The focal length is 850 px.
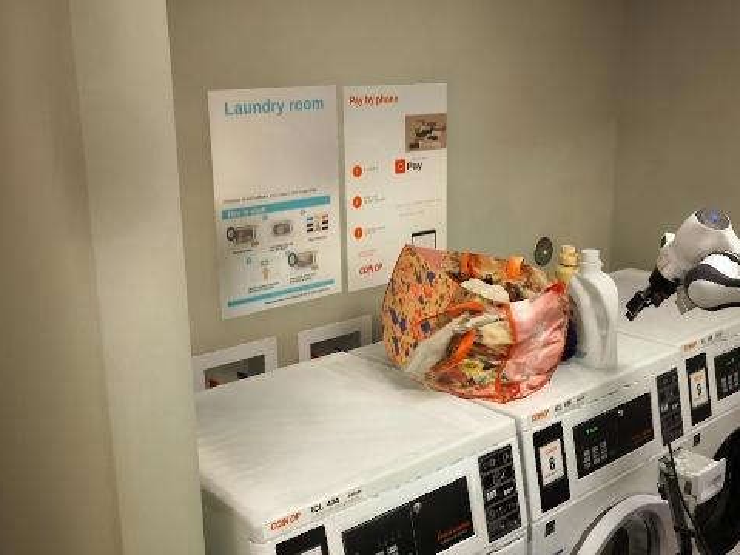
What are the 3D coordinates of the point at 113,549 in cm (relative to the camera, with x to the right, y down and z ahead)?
(-41.0, 43.5, 136.5)

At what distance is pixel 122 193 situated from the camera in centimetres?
123.0

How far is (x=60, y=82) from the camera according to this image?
47.41 inches

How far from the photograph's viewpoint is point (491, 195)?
2890 mm

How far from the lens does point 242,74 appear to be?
7.235ft

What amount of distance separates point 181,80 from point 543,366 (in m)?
1.13

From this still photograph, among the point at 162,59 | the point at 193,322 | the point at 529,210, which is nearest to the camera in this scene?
the point at 162,59

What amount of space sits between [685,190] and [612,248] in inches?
15.54

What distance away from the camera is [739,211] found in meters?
2.98

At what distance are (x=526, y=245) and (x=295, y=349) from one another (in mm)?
1029

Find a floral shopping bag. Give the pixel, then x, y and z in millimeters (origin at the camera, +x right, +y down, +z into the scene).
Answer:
[535,316], at (388, 92, 1982)

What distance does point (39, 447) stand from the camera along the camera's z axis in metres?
1.56

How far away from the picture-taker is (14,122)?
137.0cm

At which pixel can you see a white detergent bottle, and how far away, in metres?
[592, 321], 2.191 metres

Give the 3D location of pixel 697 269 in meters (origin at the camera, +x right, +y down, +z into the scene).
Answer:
(0.669, -0.017, 1.722)

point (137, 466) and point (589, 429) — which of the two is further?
point (589, 429)

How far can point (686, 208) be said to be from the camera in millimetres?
3123

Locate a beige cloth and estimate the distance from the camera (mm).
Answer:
(447, 336), 2031 mm

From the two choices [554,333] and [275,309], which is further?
[275,309]

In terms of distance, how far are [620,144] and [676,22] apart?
488 millimetres
